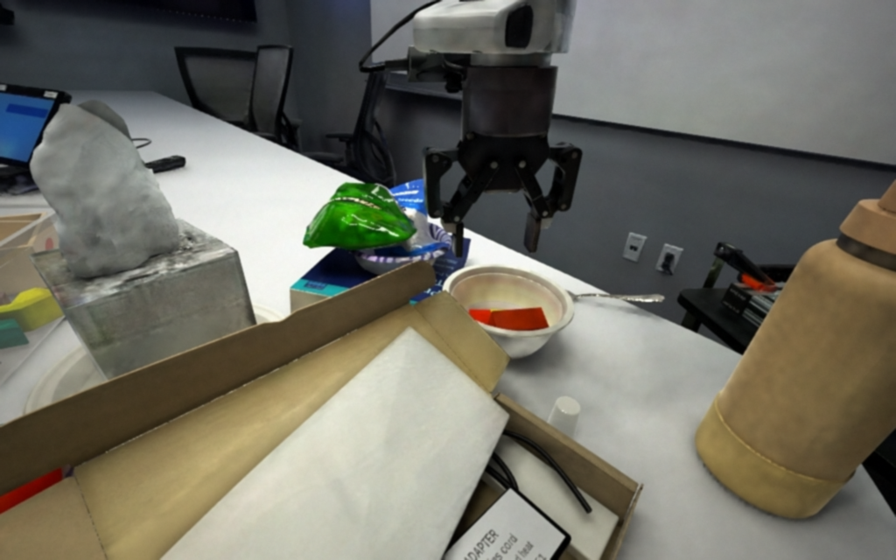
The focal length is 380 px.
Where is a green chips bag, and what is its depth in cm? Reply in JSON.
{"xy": [353, 220], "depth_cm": 45.6}
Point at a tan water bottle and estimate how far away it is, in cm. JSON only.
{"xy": [796, 423], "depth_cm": 26.4}
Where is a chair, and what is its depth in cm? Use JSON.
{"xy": [279, 129], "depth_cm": 192.9}
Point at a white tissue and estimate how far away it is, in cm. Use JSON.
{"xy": [82, 164], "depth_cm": 25.8}
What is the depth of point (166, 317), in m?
0.30
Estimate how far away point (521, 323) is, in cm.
40.8
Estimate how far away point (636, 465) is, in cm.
32.9
